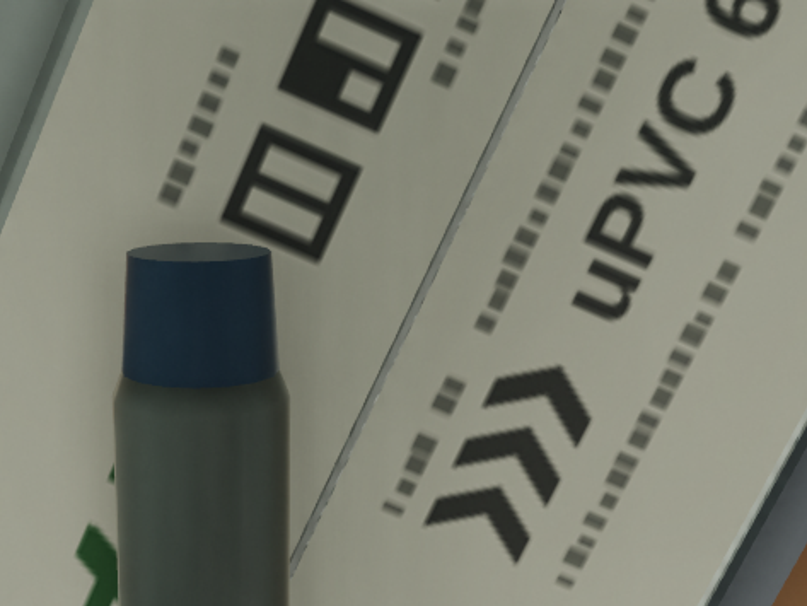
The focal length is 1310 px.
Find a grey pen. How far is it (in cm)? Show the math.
Position in the image: (217, 569)
Opposite edges: (114, 489), (289, 489)
Size in the image = 289 − 114 = 175 px
Actual size ≈ 1.3 cm
Depth = focal length × actual size ÷ size in the image = 1310 × 1.3 ÷ 175 = 9.7 cm
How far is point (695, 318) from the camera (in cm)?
12.3
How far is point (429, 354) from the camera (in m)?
0.124
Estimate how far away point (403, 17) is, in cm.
11.7
